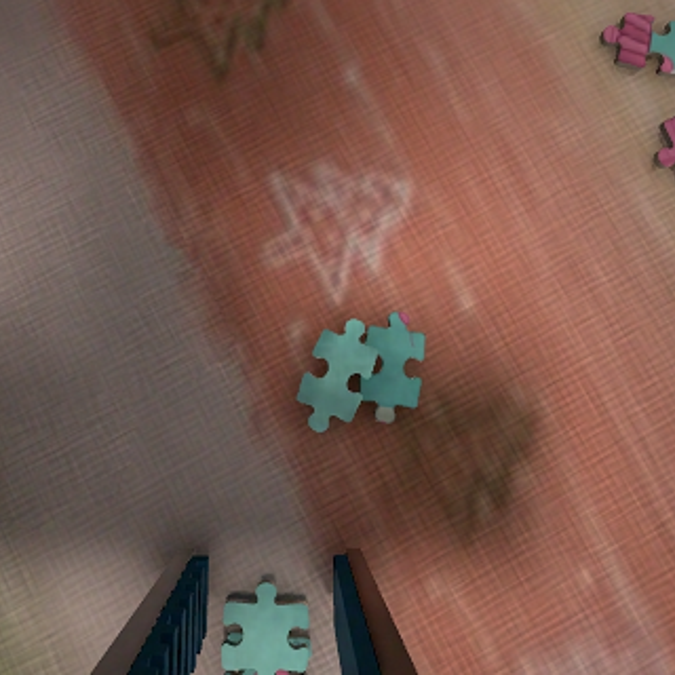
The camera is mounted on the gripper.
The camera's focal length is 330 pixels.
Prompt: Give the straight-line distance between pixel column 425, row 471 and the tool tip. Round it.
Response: 5 centimetres away.

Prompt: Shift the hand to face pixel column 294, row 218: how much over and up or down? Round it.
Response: 1 centimetre to the right and 9 centimetres up in the tool frame.

